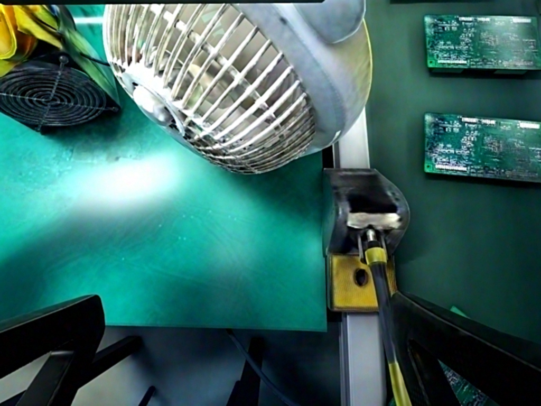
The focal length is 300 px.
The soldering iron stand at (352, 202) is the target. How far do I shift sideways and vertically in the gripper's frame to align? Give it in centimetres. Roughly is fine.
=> right 10 centimetres and down 4 centimetres
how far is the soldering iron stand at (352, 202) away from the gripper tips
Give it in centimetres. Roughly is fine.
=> 26 centimetres
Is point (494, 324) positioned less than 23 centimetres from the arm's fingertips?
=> no
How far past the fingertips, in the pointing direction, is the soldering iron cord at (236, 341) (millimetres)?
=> 259 millimetres
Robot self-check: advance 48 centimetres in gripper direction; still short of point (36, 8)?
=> no
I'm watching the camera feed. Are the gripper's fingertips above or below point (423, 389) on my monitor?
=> above
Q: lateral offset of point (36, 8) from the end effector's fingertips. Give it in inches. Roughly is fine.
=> left 9 inches
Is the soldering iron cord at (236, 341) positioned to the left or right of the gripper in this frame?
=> left
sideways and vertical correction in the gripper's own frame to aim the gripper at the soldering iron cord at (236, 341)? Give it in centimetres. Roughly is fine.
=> left 4 centimetres and down 25 centimetres
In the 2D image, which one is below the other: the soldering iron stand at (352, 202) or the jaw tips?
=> the jaw tips
